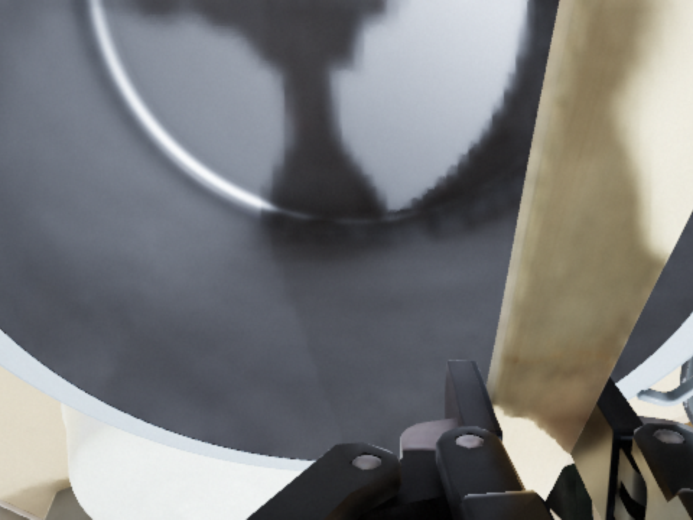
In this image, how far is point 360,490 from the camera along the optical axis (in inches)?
4.29

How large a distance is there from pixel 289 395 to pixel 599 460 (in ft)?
0.560

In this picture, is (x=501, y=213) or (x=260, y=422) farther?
(x=501, y=213)

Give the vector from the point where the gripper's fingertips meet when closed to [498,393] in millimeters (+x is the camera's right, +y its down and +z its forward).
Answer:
(-11, -7, -30)

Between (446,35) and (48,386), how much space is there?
0.675 ft

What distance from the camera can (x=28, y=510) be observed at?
72.8 centimetres

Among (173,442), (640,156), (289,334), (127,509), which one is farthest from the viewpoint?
(127,509)

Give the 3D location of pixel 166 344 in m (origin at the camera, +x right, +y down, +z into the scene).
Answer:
(-0.070, 0.033, 0.283)

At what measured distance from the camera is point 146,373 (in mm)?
269

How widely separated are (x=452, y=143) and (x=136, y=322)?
0.163 m

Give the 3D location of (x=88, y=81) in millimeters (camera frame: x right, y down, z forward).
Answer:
(-108, -75, 303)

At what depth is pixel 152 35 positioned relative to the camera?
0.305 meters

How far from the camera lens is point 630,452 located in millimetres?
127

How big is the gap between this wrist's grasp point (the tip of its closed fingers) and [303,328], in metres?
0.163

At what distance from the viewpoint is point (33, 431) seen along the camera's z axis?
0.632 metres

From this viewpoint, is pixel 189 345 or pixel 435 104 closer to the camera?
pixel 189 345

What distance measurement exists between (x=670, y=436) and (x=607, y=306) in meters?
0.027

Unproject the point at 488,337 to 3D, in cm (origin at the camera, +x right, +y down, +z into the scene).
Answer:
(6.0, 3.2, 29.4)

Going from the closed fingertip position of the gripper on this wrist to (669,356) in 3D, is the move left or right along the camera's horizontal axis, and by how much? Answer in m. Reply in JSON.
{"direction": "right", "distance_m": 0.063}

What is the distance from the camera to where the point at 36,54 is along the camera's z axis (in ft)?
0.856

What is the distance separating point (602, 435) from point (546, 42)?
209 millimetres

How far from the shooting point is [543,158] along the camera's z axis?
0.303ft

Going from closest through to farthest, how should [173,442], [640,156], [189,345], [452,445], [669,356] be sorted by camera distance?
[640,156] → [452,445] → [669,356] → [173,442] → [189,345]

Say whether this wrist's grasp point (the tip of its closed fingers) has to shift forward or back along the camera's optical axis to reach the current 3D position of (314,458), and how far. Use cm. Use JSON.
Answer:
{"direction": "forward", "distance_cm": 10.3}

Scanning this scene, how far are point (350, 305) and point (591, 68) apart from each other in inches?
10.07

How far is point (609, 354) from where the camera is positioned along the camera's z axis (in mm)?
126

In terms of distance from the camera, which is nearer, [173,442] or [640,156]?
[640,156]
